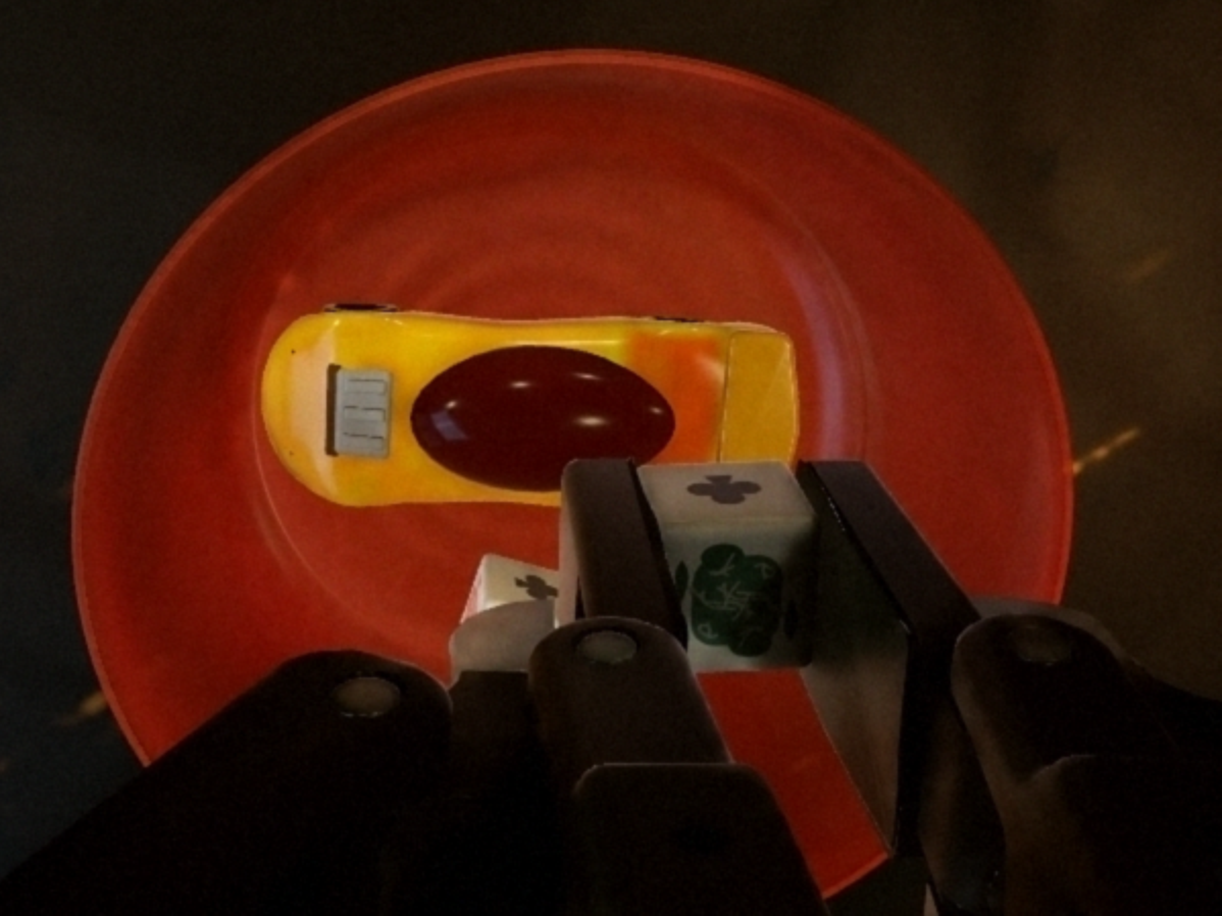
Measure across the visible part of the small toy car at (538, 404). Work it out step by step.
Physical span: about 7.4 cm
Edge pixels: (261, 404), (799, 404)
Span in the image = 799 - 261 = 538 px
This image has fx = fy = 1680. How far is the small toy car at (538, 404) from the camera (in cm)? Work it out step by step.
Distance = focal length * physical span / span in the image = 1680 * 7.4 / 538 = 23.1 cm
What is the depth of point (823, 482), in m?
0.16
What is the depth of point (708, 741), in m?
0.11
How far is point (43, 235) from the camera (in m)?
0.24
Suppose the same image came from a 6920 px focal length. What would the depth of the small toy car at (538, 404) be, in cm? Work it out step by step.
Distance = focal length * physical span / span in the image = 6920 * 7.4 / 538 = 95.2 cm
